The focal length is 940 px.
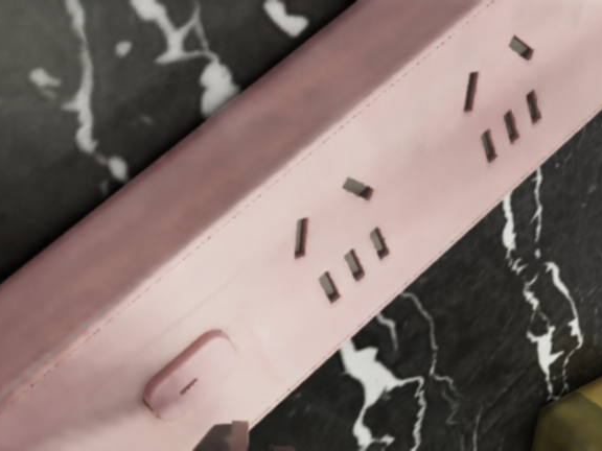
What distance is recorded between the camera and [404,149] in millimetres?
169

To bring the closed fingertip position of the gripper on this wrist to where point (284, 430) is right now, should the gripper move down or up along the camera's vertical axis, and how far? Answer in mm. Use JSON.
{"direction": "down", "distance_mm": 21}

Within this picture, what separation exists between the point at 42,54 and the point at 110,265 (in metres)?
0.036

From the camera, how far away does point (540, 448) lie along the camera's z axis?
0.297 metres

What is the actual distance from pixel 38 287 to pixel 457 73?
0.268 feet

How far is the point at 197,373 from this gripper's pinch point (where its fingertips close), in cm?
2.2

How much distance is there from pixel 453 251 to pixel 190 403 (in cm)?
9.8

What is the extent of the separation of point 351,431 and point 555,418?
80mm

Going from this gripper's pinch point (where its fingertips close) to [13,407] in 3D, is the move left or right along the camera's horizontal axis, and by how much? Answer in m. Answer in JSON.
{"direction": "left", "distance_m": 0.035}

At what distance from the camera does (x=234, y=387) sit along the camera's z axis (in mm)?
167

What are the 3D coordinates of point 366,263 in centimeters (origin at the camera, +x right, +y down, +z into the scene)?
(1.2, 0.7, 17.5)

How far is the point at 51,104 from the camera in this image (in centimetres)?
15.5

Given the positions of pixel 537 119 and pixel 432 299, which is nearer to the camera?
pixel 537 119

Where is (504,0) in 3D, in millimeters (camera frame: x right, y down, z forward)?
(36, -40, 168)

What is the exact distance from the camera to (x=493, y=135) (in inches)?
7.16

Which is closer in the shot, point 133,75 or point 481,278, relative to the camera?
point 133,75

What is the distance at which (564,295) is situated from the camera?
27.7 centimetres

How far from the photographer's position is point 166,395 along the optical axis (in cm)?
15.5

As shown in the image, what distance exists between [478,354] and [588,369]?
0.061 meters

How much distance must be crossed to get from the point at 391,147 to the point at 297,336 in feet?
0.125

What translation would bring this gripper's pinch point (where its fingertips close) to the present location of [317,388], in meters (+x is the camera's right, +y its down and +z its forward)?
(0.012, 0.011, 0.088)

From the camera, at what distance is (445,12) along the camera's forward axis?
0.549 ft

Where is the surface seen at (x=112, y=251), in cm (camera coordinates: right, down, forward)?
(-3.1, 0.4, 15.5)

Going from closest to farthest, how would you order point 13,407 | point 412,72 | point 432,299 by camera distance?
point 13,407, point 412,72, point 432,299

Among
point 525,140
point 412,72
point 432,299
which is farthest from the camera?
point 432,299

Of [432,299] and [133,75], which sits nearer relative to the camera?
[133,75]

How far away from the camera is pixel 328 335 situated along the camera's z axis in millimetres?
177
